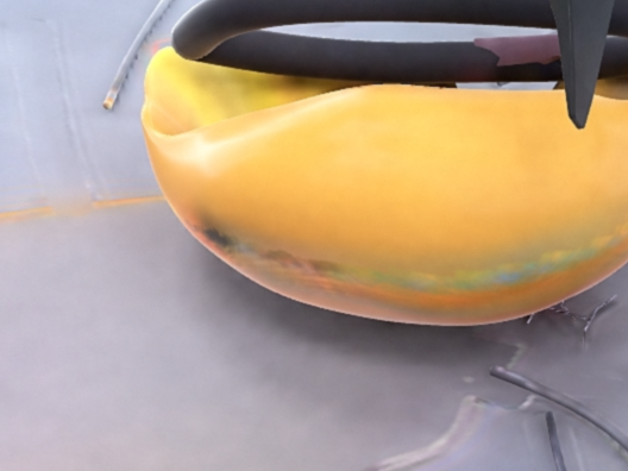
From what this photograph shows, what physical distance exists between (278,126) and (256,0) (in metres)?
0.054

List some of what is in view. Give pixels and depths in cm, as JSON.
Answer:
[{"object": "long thin tube", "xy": [120, 77], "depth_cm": 128.9}, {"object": "yellow-orange hard hat", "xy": [325, 195], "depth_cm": 98.8}]

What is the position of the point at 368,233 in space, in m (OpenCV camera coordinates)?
(0.021, -0.001, 0.989)

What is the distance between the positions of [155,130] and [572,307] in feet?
0.651

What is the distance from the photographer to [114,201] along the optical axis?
119.2 centimetres

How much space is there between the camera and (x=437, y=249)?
0.989m

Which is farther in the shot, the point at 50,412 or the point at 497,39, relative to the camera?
the point at 497,39

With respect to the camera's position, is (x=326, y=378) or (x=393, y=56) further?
(x=393, y=56)

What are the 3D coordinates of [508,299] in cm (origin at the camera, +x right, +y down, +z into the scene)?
(7.9, 2.6, 101.3)

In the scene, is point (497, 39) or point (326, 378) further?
point (497, 39)

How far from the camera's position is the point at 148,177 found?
1209 millimetres

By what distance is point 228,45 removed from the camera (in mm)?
1125

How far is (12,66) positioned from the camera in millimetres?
1318

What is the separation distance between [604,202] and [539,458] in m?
0.106

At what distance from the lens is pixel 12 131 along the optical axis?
1257mm

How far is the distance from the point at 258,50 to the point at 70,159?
13.9 centimetres

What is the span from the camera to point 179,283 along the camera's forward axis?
44.33 inches

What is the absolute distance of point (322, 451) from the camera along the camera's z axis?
3.320 ft
